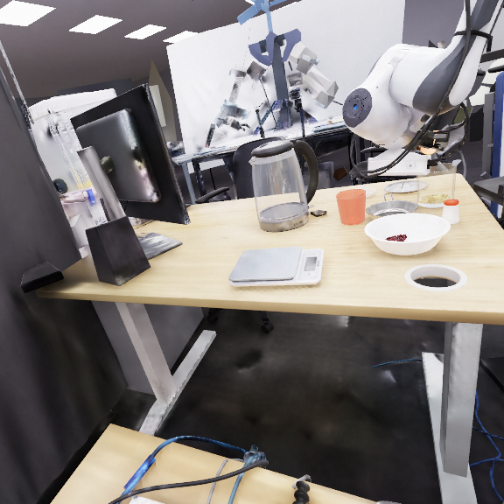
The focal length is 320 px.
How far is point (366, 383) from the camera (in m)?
1.278
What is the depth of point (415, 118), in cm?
67.2
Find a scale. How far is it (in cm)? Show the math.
Position in the image: (301, 273)
Edge pixels: (233, 267), (322, 265)
Size in the image = sqrt((322 - 233)^2 + (267 - 265)^2) = 89 px
Actual size: about 19.9 cm
Distance = focal length * actual size / size in the image = 320 * 19.9 / 89 = 71.6 cm
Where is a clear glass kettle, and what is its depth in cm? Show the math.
Position in the image: (276, 193)
Edge pixels: (280, 141), (292, 230)
Size in the image = sqrt((292 - 280)^2 + (230 - 141)^2) = 90 px
Actual size: about 25.5 cm
Distance = focal length * actual size / size in the image = 320 * 25.5 / 90 = 90.7 cm
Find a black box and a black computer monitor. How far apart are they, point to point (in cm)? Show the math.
Black box: pixel (109, 242), depth: about 86.8 cm
Black computer monitor: pixel (142, 158), depth: about 87.6 cm
Gap in the image plane: about 24.6 cm
Depth gap = 87.6 - 86.8 = 0.8 cm
Distance = sqrt(gap in the image plane^2 + depth gap^2) = sqrt(24.6^2 + 0.8^2) = 24.6 cm
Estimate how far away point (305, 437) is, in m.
1.140
